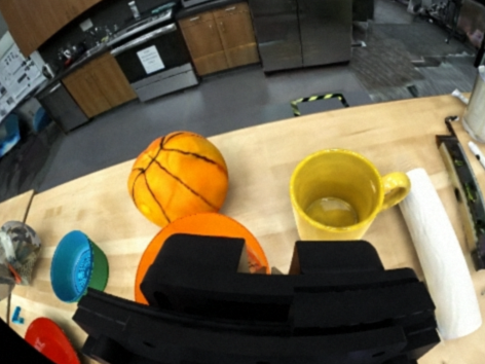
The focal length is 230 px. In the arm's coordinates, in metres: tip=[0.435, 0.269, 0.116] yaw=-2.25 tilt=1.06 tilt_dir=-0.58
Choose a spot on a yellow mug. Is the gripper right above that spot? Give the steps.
Yellow mug: pixel (335, 197)
Spot straight below the gripper: (284, 287)
Offset right in the picture ≈ 0.068 m
Offset up in the picture ≈ 0.110 m
Picture right, in the arm's axes = (cos(yaw), sin(yaw)) = (cos(-2.25), sin(-2.25)) = (-0.628, -0.778)
Picture up, in the arm's axes = (-sin(yaw), cos(yaw)) = (0.778, -0.628)
Move = offset right × picture right + offset up × picture up = 0.068 × (-0.628, -0.778) + 0.110 × (0.778, -0.628) = (0.043, -0.122) m
Target = tip + move = (0.435, 0.269) + (0.043, -0.122) = (0.478, 0.147) m
Distance to move = √(0.043² + (-0.122)²) = 0.129 m
Lined up (within 0.02 m)? 0.129 ≥ 0.02, so no
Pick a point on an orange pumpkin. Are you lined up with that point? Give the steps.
Orange pumpkin: pixel (193, 164)
Spot straight below the gripper: (284, 287)
Offset right in the picture ≈ -0.092 m
Offset up in the picture ≈ 0.116 m
Picture right, in the arm's axes = (cos(yaw), sin(yaw)) = (cos(-2.25), sin(-2.25)) = (-0.628, -0.778)
Picture up, in the arm's axes = (-sin(yaw), cos(yaw)) = (0.778, -0.628)
Move = offset right × picture right + offset up × picture up = -0.092 × (-0.628, -0.778) + 0.116 × (0.778, -0.628) = (0.148, -0.001) m
Target = tip + move = (0.435, 0.269) + (0.148, -0.001) = (0.583, 0.268) m
Distance to move = √(0.148² + (-0.001)²) = 0.148 m
Lined up (within 0.02 m)? 0.148 ≥ 0.02, so no
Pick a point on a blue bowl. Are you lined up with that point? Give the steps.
Blue bowl: pixel (66, 280)
Spot straight below the gripper: (284, 287)
Offset right in the picture ≈ -0.364 m
Offset up in the picture ≈ -0.049 m, ignoring height (the point only appears above the landing spot because of the viewpoint)
Picture right, in the arm's axes = (cos(yaw), sin(yaw)) = (cos(-2.25), sin(-2.25)) = (-0.628, -0.778)
Picture up, in the arm's axes = (-sin(yaw), cos(yaw)) = (0.778, -0.628)
Move = offset right × picture right + offset up × picture up = -0.364 × (-0.628, -0.778) + (-0.049) × (0.778, -0.628) = (0.190, 0.314) m
Target = tip + move = (0.435, 0.269) + (0.190, 0.314) = (0.625, 0.583) m
Distance to move = √(0.190² + 0.314²) = 0.367 m
Lined up (within 0.02 m)? 0.367 ≥ 0.02, so no
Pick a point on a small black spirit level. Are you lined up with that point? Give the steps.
Small black spirit level: pixel (484, 240)
Spot straight below the gripper: (284, 287)
Offset right in the picture ≈ 0.273 m
Offset up in the picture ≈ 0.021 m
Picture right, in the arm's axes = (cos(yaw), sin(yaw)) = (cos(-2.25), sin(-2.25)) = (-0.628, -0.778)
Picture up, in the arm's axes = (-sin(yaw), cos(yaw)) = (0.778, -0.628)
Move = offset right × picture right + offset up × picture up = 0.273 × (-0.628, -0.778) + 0.021 × (0.778, -0.628) = (-0.155, -0.226) m
Target = tip + move = (0.435, 0.269) + (-0.155, -0.226) = (0.280, 0.043) m
Distance to move = √((-0.155)² + (-0.226)²) = 0.274 m
Lined up (within 0.02 m)? 0.274 ≥ 0.02, so no
